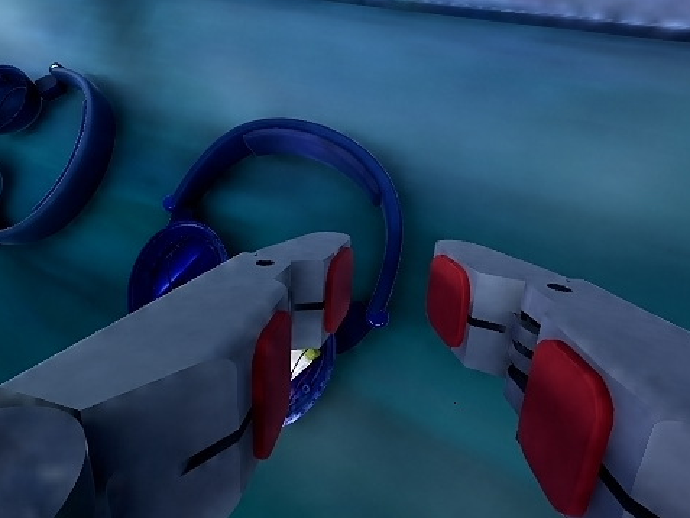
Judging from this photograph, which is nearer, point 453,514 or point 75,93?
point 453,514

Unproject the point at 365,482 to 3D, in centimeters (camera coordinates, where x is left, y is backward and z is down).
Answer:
(-0.9, -18.9, 12.2)

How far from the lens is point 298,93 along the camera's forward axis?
24.2 centimetres

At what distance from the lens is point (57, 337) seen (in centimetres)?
23.2

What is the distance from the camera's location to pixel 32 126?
0.912 feet

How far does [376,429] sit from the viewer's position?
0.193m

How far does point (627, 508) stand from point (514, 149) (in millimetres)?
198

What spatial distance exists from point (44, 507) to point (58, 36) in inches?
18.10

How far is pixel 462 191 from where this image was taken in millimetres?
211

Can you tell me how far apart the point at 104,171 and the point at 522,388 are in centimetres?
31.2

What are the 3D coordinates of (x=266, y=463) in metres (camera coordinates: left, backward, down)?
(0.048, -0.197, 0.120)

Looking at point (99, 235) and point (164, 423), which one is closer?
point (164, 423)

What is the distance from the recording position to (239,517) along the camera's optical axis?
19.3cm

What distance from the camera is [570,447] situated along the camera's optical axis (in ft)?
0.220

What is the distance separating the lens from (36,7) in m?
0.312

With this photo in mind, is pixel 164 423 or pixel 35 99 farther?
pixel 35 99

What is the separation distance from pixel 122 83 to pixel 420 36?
0.264 m
